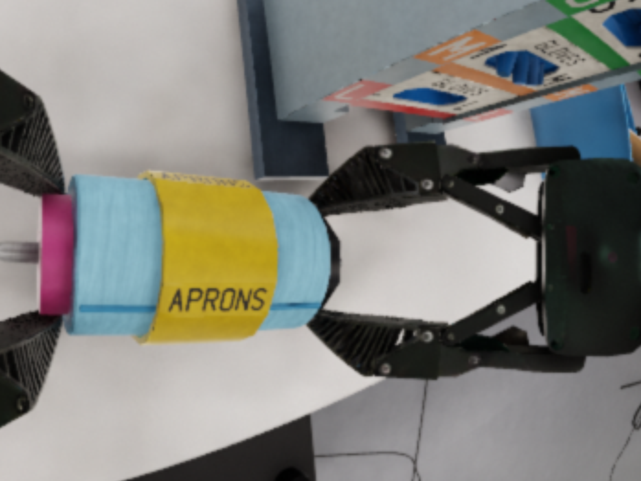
[INFO] which nearer the sleeve @ (x=224, y=232) or the end disc @ (x=57, y=234): the end disc
[INFO] the point at (x=283, y=226) compared to the apron roll @ (x=129, y=219), nearer: the apron roll @ (x=129, y=219)
[INFO] camera range to the point at (x=483, y=235): 16.6 inches
[INFO] the point at (x=259, y=364) z distance from camera: 10.8 inches
[INFO] line length the sleeve @ (x=224, y=232) to the apron roll @ (x=129, y=219): 1.5 inches
[INFO] depth of the point at (x=215, y=390): 10.1 inches
